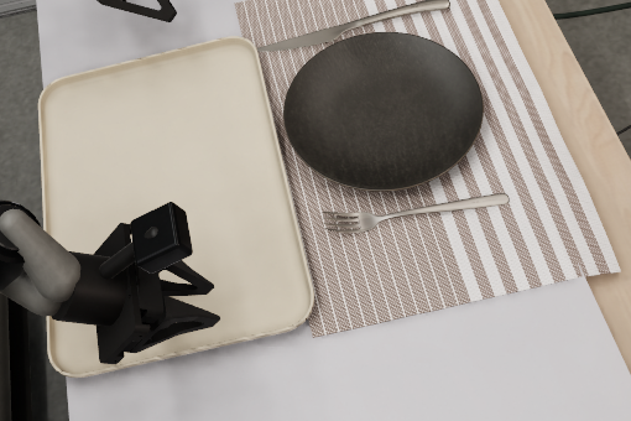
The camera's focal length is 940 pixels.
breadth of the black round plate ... 210 mm
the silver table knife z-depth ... 1091 mm
